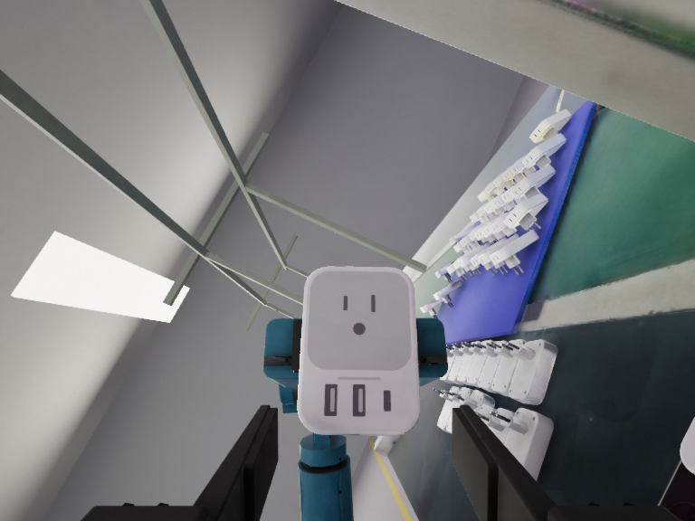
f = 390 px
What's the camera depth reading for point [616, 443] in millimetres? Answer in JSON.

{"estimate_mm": 354}

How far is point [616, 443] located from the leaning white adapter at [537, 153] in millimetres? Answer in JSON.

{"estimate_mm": 619}

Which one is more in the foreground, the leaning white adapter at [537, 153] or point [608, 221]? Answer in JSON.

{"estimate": "point [608, 221]"}

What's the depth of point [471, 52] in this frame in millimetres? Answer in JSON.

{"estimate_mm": 223}

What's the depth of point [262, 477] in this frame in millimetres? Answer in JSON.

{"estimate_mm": 129}

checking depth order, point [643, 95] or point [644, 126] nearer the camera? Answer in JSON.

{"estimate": "point [643, 95]"}

